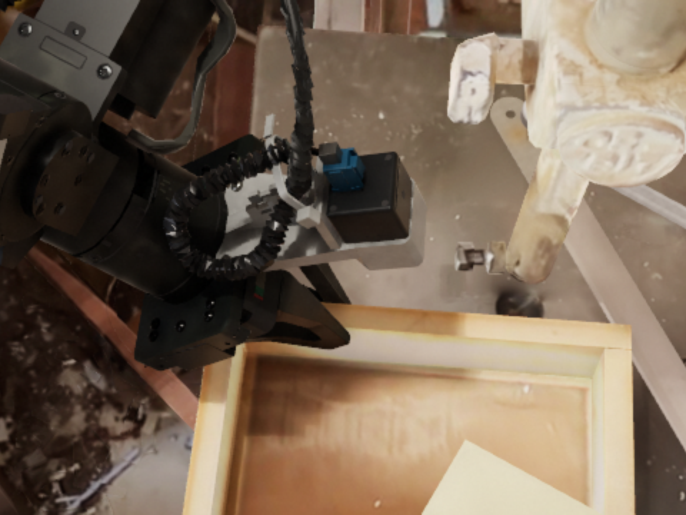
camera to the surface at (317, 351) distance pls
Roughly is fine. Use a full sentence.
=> Relative to the camera, the surface at (317, 351) sits at a depth of 0.68 meters.
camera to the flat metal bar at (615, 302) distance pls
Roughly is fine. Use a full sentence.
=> Relative to the camera, the flat metal bar at (615, 302) sits at a depth of 0.73 meters.
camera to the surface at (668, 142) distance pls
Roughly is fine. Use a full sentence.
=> Relative to the camera, the surface at (668, 142) sits at a depth of 0.50 meters.
